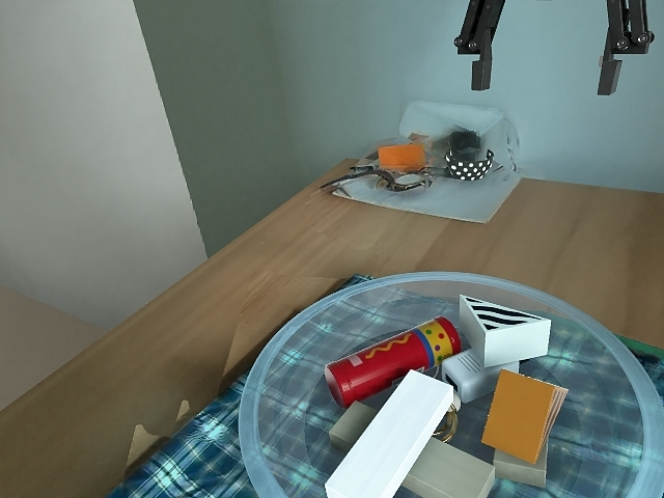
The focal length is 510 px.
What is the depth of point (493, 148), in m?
0.63
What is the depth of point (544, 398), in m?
0.27
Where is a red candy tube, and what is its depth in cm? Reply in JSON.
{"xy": [392, 362], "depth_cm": 32.3}
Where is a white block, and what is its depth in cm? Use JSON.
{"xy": [380, 462], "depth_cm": 26.2}
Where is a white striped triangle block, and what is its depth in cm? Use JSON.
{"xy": [485, 327], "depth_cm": 30.8}
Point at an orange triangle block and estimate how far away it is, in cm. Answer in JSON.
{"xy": [517, 427], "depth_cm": 27.2}
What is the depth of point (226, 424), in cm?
33.1
